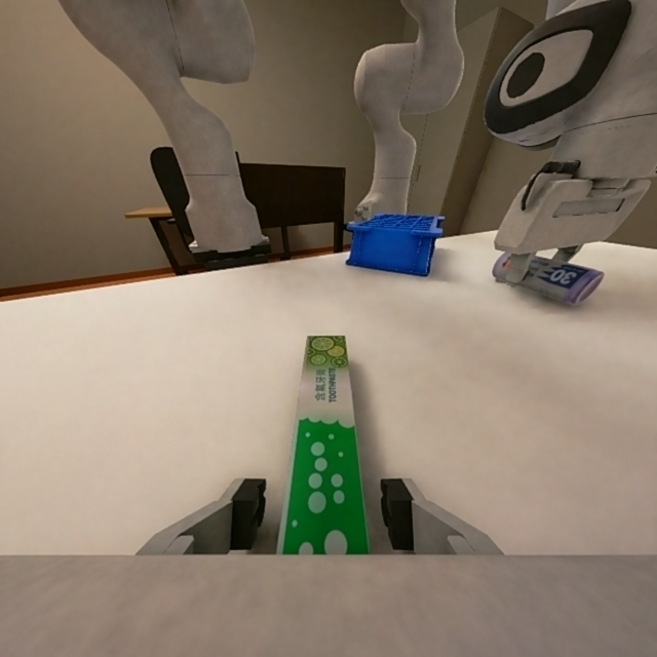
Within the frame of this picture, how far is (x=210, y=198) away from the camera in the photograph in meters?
0.40

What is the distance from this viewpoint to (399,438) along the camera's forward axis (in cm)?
12.8

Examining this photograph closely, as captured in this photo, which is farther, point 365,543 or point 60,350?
point 60,350

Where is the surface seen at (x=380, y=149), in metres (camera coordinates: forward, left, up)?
(0.542, -0.145, 0.501)

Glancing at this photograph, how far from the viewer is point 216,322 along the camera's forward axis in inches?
9.37

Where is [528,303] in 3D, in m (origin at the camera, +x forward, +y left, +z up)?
(0.274, -0.282, 0.036)

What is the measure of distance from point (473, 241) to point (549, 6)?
390 millimetres

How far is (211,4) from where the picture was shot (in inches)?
10.70

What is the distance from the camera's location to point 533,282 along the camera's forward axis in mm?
288

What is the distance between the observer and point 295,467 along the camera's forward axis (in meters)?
0.09

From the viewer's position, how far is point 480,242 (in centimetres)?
56.9

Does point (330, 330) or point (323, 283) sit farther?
point (323, 283)

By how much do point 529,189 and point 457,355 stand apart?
0.20 metres

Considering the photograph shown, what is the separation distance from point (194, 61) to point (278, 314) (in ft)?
1.48

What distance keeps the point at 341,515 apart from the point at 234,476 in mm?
68

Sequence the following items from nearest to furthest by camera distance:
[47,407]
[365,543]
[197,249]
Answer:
[365,543] → [47,407] → [197,249]

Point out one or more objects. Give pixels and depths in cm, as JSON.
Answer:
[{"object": "purple cylinder", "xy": [546, 279], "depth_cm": 27.3}, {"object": "long box", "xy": [322, 466], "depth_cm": 9.2}, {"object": "blue container", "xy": [410, 249], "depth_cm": 34.6}]

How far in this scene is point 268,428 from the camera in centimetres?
13.3
